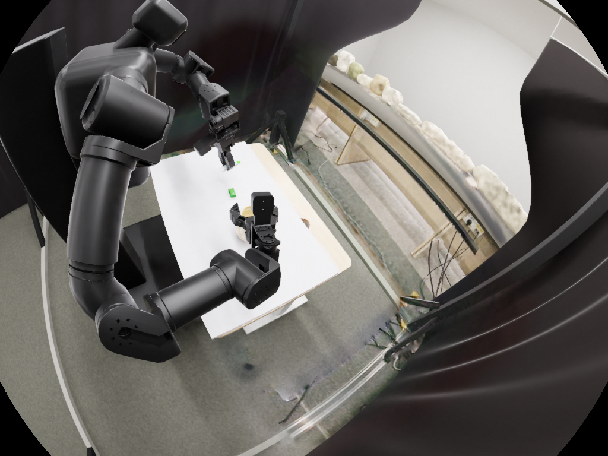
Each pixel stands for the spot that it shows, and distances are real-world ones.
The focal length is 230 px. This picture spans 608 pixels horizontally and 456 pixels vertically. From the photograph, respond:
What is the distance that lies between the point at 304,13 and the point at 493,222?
2211mm

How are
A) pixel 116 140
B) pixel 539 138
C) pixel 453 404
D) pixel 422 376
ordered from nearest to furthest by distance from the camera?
pixel 116 140 → pixel 453 404 → pixel 539 138 → pixel 422 376

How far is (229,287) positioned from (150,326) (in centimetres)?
17.3

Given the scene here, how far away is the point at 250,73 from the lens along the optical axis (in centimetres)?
162.9

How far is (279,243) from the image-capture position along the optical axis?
0.509 meters

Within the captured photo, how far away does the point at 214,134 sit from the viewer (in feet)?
2.244

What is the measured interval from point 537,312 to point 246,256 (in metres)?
1.135

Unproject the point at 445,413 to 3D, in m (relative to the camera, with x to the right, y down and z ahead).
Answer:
(0.528, 0.692, 0.566)

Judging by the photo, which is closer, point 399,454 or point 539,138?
point 399,454

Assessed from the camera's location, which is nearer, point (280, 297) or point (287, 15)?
point (280, 297)

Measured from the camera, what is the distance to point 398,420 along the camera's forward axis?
0.755 metres

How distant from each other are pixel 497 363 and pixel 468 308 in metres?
0.610

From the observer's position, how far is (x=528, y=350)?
1.586ft

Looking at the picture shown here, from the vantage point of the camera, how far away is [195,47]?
1187 mm

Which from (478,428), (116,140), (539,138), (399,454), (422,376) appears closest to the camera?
(116,140)

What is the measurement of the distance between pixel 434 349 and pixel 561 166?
1.245 meters

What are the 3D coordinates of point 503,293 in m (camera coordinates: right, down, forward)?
(1.081, 0.356, 0.915)

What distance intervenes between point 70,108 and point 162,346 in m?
0.444

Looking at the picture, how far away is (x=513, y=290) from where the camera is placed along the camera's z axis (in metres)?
0.846

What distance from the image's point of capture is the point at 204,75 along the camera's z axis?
27.99 inches

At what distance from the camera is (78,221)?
0.200m

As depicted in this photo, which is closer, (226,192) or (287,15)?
(226,192)

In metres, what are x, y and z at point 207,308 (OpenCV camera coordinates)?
(-0.172, 0.143, 0.377)
